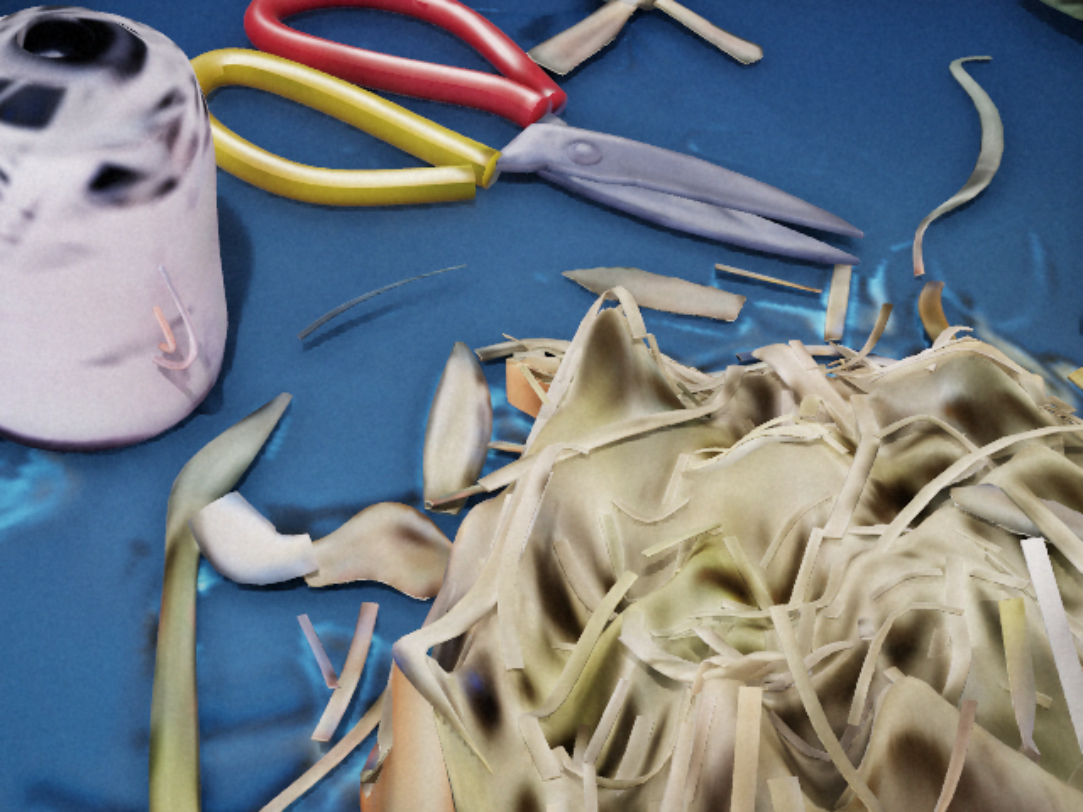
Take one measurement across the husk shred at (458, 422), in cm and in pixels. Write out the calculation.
Actual span ≈ 1.7 cm
Edges: (428, 419), (492, 426)
Apparent span = √((492 − 428)² + (426 − 419)²) = 64 px
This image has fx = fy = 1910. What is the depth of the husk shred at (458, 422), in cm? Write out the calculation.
Distance = focal length × actual span ÷ apparent span = 1910 × 1.7 ÷ 64 = 50.7 cm
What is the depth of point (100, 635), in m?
0.442
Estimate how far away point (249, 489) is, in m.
0.479
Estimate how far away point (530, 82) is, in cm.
60.4
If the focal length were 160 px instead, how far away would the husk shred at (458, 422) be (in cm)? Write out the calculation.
Distance = focal length × actual span ÷ apparent span = 160 × 1.7 ÷ 64 = 4.2 cm
